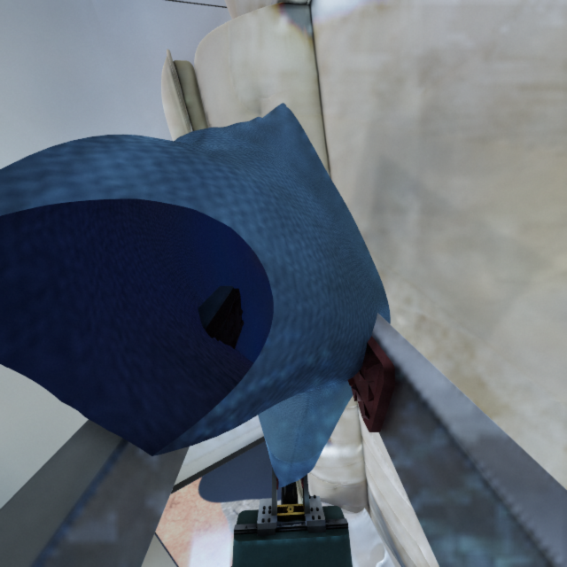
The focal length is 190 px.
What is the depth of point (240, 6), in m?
0.570
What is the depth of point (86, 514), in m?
0.017
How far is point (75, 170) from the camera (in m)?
0.013
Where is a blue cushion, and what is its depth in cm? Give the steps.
Pixel: (113, 339)
Opposite edges: (160, 139), (212, 437)
Size in the image = sqrt((212 - 160)**2 + (437 - 139)**2) = 303 px
Real size ~ 2.8 cm
Depth = focal length * real size / size in the image = 190 * 2.8 / 303 = 1.8 cm
